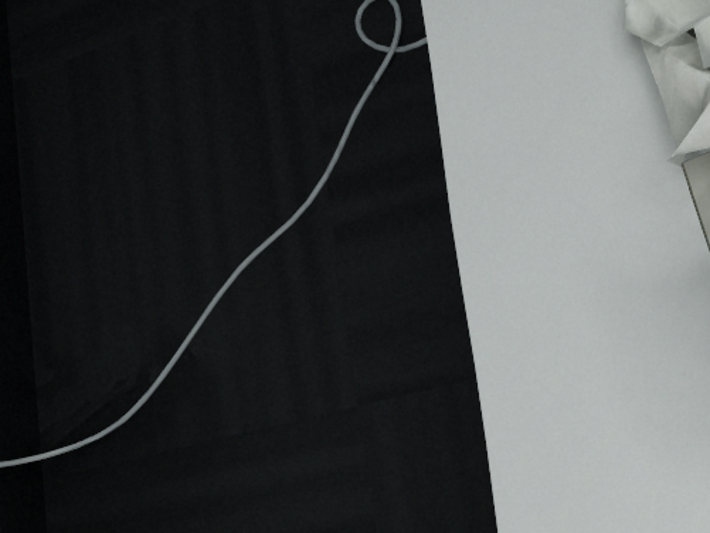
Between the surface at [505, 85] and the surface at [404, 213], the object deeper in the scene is the surface at [404, 213].
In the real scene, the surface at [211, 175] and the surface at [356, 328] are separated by 0.32 metres, point to point.
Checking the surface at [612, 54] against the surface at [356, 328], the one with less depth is the surface at [612, 54].
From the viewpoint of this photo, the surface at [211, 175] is 1.61 metres away.
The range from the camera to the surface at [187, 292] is 1.59 metres.
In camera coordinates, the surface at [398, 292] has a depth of 1.44 metres.
